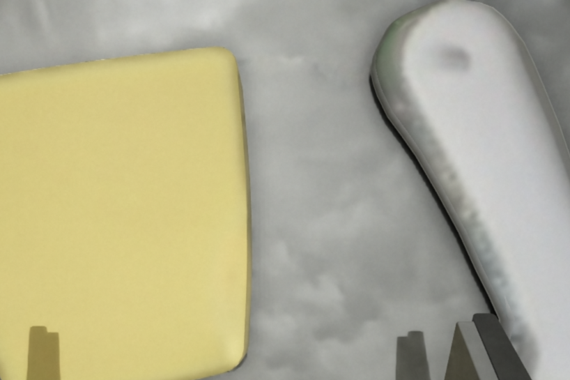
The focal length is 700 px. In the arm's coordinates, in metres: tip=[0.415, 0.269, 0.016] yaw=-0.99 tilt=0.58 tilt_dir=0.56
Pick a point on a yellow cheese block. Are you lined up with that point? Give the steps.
Yellow cheese block: pixel (150, 211)
Going straight down, the gripper lands at: (226, 329)
Error right in the image ≈ -0.019 m
Error up in the image ≈ 0.031 m
Image right, in the arm's axes = (cos(yaw), sin(yaw)) = (cos(-0.99), sin(-0.99)) = (0.549, -0.836)
Image up, in the arm's axes = (-sin(yaw), cos(yaw)) = (0.836, 0.549)
Move = error right × image right + error up × image up = -0.019 × (0.549, -0.836) + 0.031 × (0.836, 0.549) = (0.015, 0.033) m
Target = tip + move = (0.415, 0.269) + (0.015, 0.033) = (0.430, 0.302) m
Length of the move = √(0.015² + 0.033²) = 0.036 m
Lined up (within 0.02 m)? 0.036 ≥ 0.02, so no
